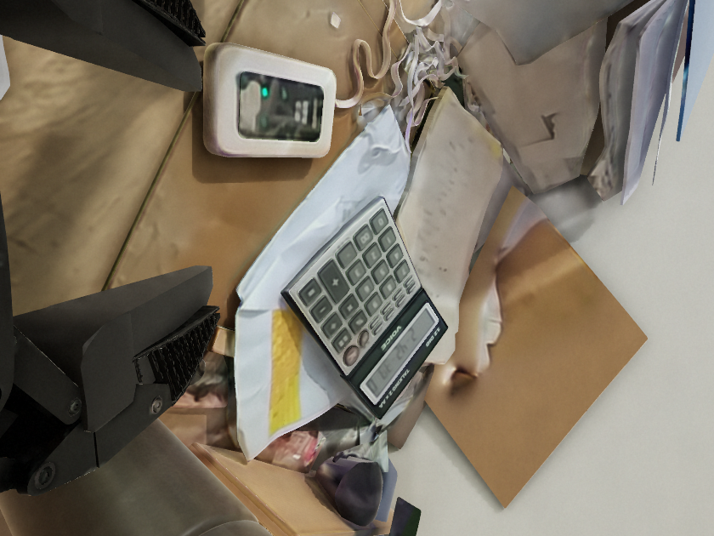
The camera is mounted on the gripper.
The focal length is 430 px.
<question>What is the depth value of the white envelope near (x=298, y=390)? In millimetres, please.</question>
<answer>About 383 mm</answer>
<question>What is the depth value of the cardboard sheet near (x=533, y=349)? In millimetres, please.</question>
<answer>About 497 mm</answer>
<question>What is the depth value of the white rounded rectangular box near (x=296, y=111)? In millimetres, please.</question>
<answer>About 282 mm</answer>
<question>What is the depth value of the gray calculator near (x=364, y=293)? In millimetres, please.</question>
<answer>About 386 mm</answer>
